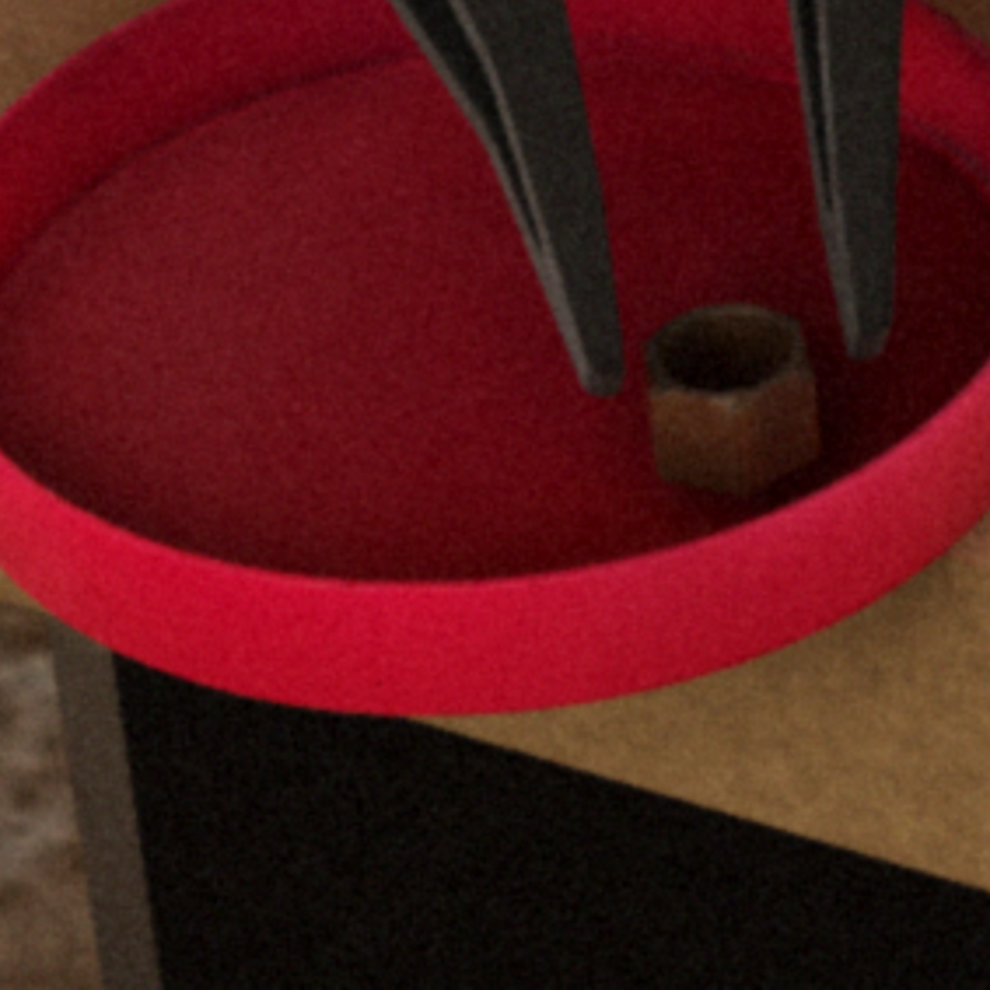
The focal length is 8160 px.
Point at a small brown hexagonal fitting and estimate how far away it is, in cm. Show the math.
Location: (711, 386)
Opposite edges: (643, 408), (814, 391)
Apparent size = √((814 − 643)² + (408 − 391)²) = 172 px
Actual size ≈ 1.7 cm
Distance from the camera = focal length × actual size / apparent size = 8160 × 1.7 / 172 = 80.7 cm
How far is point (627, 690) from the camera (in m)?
0.806
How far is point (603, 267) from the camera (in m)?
0.816
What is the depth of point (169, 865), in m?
1.588
